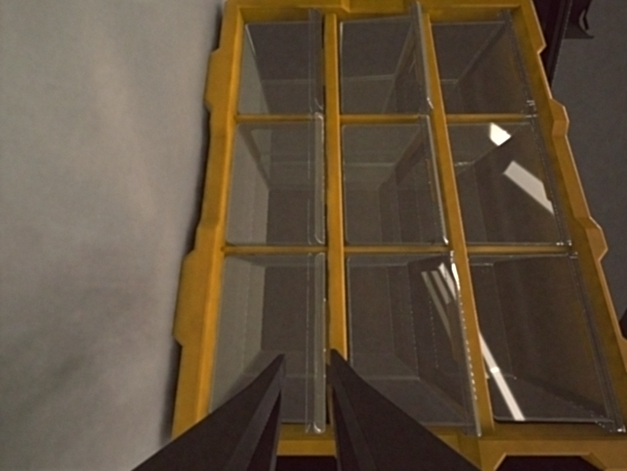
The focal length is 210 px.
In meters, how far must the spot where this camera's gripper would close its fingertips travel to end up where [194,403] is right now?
0.089

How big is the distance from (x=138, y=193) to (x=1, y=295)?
6.5cm

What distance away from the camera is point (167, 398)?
13.8cm

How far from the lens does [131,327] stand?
0.111 metres

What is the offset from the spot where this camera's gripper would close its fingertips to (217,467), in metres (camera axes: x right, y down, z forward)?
(-0.015, -0.020, -0.064)

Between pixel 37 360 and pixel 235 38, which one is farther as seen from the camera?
pixel 235 38

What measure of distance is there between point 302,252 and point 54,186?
0.129 meters

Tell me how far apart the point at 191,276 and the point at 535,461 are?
1883 mm

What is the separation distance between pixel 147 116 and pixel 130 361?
136 mm

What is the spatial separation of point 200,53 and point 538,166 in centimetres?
30.6

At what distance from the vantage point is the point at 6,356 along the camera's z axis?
6.6 cm

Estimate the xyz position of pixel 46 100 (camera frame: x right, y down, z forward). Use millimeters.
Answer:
(-97, -49, 76)

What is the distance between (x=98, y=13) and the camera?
94 mm

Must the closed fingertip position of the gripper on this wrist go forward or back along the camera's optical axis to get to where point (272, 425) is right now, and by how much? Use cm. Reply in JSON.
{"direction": "back", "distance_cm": 2.2}

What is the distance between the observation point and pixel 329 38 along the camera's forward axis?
20.3cm

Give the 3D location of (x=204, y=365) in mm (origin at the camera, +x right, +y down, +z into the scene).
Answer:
(-73, 87, 141)

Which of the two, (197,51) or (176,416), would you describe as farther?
(197,51)

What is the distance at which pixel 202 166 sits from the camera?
0.600ft

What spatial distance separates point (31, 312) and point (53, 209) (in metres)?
0.037

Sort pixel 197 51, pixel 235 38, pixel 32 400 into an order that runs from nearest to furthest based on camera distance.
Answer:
1. pixel 32 400
2. pixel 197 51
3. pixel 235 38

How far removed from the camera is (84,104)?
3.47 inches

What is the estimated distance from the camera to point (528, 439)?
0.128m

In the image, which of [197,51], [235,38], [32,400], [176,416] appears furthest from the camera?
[235,38]

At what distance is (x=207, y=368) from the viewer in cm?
14.4

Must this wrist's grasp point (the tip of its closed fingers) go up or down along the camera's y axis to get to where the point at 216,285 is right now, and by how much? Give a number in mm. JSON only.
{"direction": "up", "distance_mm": 26}

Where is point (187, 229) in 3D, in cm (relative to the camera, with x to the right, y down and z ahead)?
(-9.7, -0.4, 16.0)
